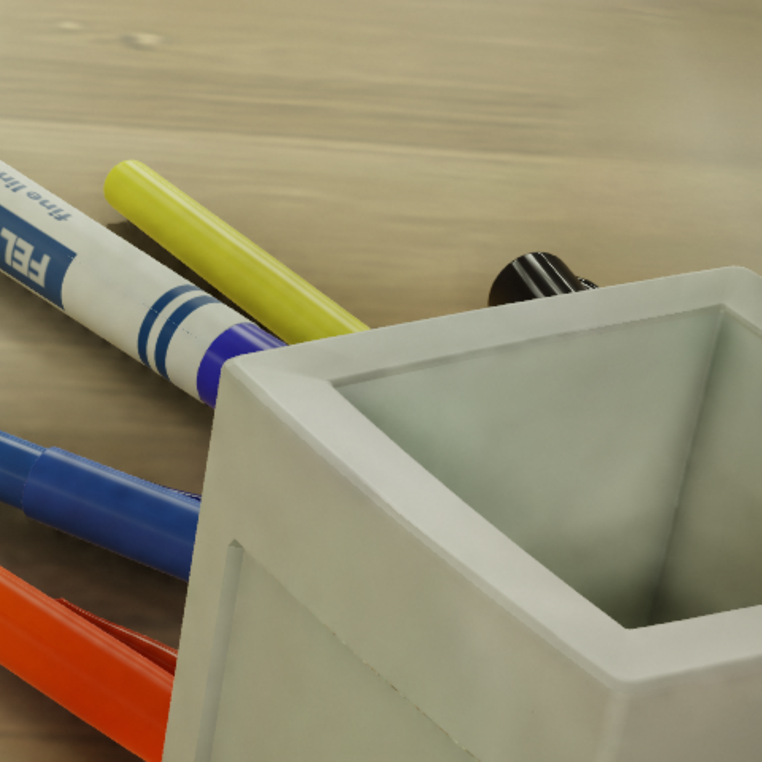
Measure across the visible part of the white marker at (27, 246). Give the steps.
Real span ≈ 1.4 cm
Edges: (9, 276), (59, 198)
Span in pixels = √((59 − 9)² + (276 − 198)²) = 93 px
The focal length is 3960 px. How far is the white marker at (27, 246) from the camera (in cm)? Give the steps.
Depth = focal length × real span ÷ span in pixels = 3960 × 1.4 ÷ 93 = 59.6 cm
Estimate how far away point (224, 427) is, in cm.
39.6
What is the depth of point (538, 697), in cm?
35.7
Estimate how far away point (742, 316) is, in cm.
41.9
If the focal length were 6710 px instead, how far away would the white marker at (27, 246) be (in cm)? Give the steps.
Depth = focal length × real span ÷ span in pixels = 6710 × 1.4 ÷ 93 = 101.0 cm
